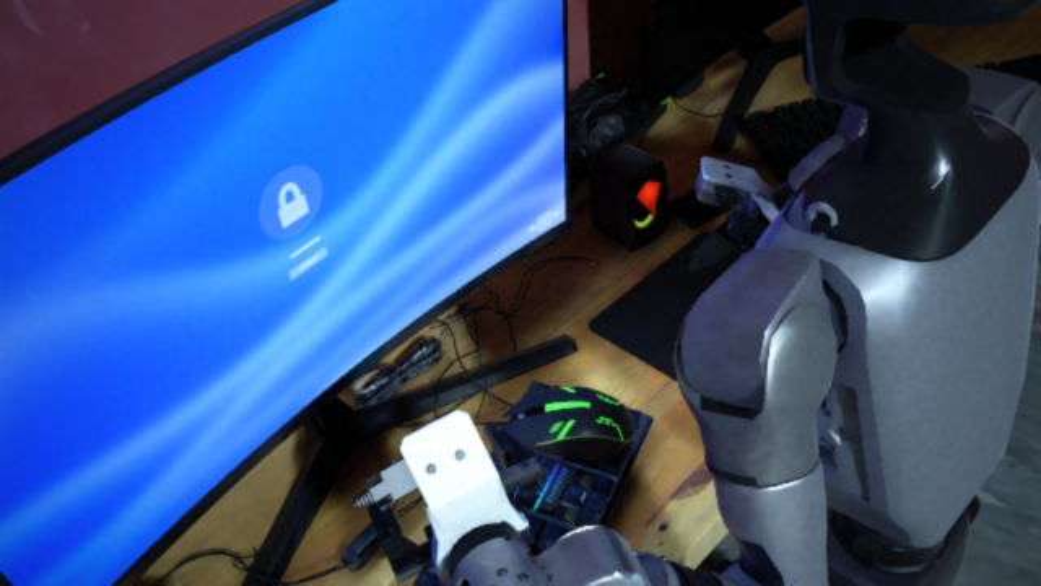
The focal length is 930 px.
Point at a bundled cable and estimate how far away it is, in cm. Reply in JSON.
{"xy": [397, 376], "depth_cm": 97.3}
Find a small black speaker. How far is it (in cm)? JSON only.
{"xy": [618, 204], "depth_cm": 106.8}
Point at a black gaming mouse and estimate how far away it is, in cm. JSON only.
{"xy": [592, 417], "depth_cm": 83.6}
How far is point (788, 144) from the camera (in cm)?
119.6
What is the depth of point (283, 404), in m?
0.81
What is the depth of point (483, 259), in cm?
93.3
